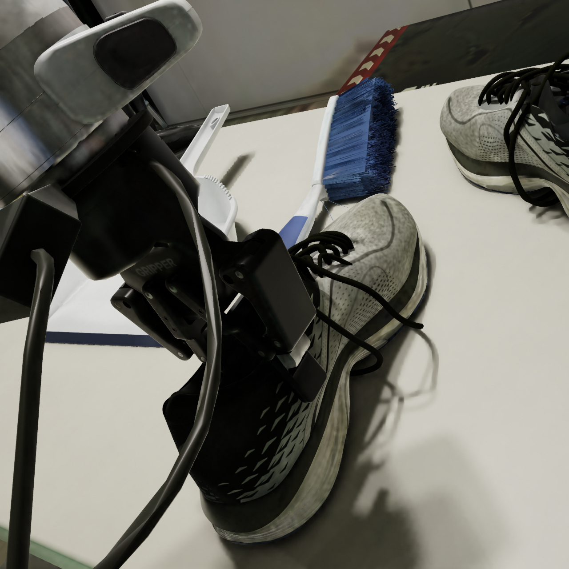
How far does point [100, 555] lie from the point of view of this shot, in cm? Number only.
44.6

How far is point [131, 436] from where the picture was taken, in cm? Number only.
52.6

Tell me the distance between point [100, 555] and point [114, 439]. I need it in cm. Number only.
10.5

